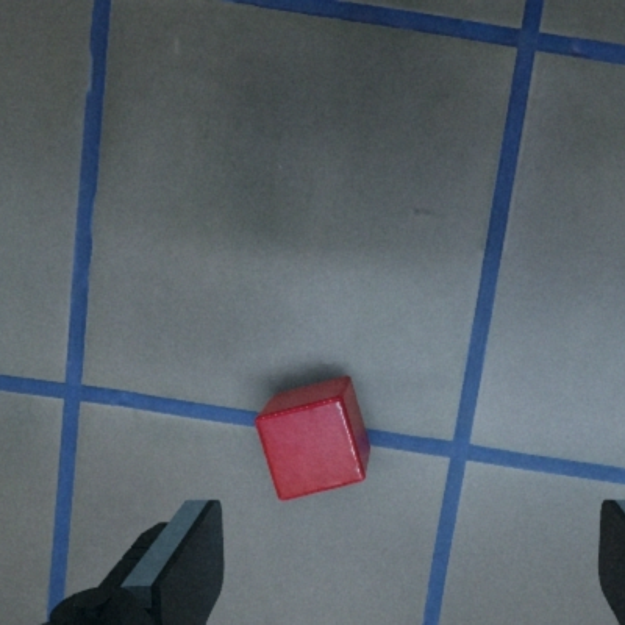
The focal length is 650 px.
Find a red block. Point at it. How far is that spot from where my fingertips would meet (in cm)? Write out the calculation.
Where the fingertips would meet: at (411, 526), depth ≈ 15.2 cm
Red block: at (296, 421), depth ≈ 34.2 cm
Forward = object depth - fingertip depth = 34.2 - 15.2 = 19.0 cm
Right of the fingertips ≈ -5.7 cm
Down from the fingertips ≈ 0.7 cm
Distance = √(forward² + right² + down²) = √(19.0² + (-5.7)² + 0.7²) = 19.8 cm
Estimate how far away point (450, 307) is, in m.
0.383
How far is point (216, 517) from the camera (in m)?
0.141
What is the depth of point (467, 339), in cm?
38.5
